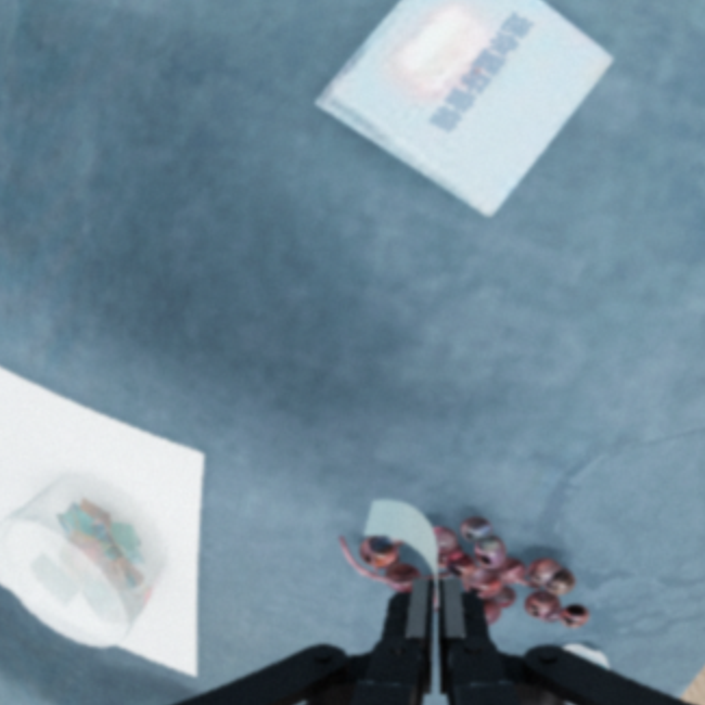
Which one is farther, camera-wise: the clear plastic jar at <105, 510> or the light blue box at <452, 61>? Reply in plain English.
That would be the clear plastic jar.
Depth to the spot at pixel <365, 100>, please. Reply in plain English.
Maybe 170 mm.
Depth reading at the white paper at <11, 443>? Reply in plain English.
Its depth is about 348 mm.
Please tell me the depth of the pale curved strip at <404, 515> as seen from the camera. Reply in plain English.
About 166 mm.
In terms of distance to the camera, which is greater: the spot at pixel <428, 81> or the spot at pixel <543, 571>? Reply in plain English.
I'd go with the spot at pixel <543, 571>.
